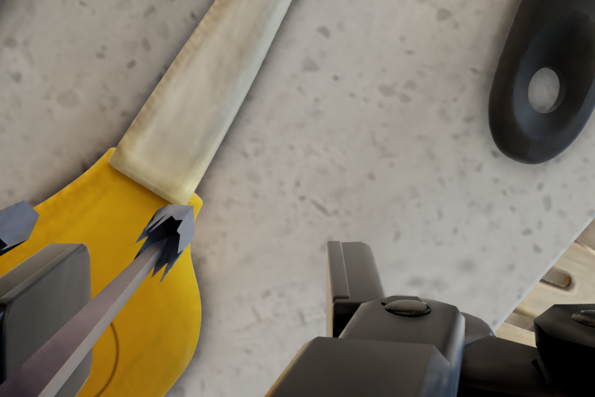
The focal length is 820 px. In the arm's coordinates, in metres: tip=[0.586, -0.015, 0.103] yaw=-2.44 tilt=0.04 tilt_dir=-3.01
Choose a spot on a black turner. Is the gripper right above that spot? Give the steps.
Black turner: pixel (590, 23)
Spot straight below the gripper: (242, 203)
Error right in the image ≈ 0.085 m
Error up in the image ≈ 0.048 m
Image right, in the arm's axes = (cos(yaw), sin(yaw)) = (cos(-2.44), sin(-2.44)) = (-0.764, -0.645)
Image up, in the arm's axes = (-sin(yaw), cos(yaw)) = (0.645, -0.764)
Move = error right · image right + error up · image up = 0.085 · (-0.764, -0.645) + 0.048 · (0.645, -0.764) = (-0.034, -0.091) m
Goal = tip + move = (0.586, -0.015) + (-0.034, -0.091) = (0.552, -0.106) m
Distance to move = √((-0.034)² + (-0.091)²) = 0.097 m
Lined up (within 0.02 m)? 0.097 ≥ 0.02, so no
